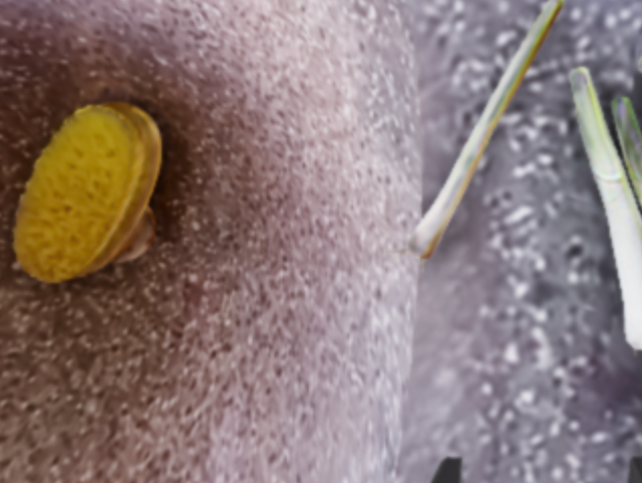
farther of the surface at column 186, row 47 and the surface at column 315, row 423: The surface at column 186, row 47.
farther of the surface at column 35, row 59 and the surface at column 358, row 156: The surface at column 35, row 59.
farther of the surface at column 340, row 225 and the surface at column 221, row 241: The surface at column 221, row 241.
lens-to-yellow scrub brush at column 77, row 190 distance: 40.8 centimeters.
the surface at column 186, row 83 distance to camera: 39.2 centimeters.
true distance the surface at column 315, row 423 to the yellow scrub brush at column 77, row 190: 22.0 centimeters.
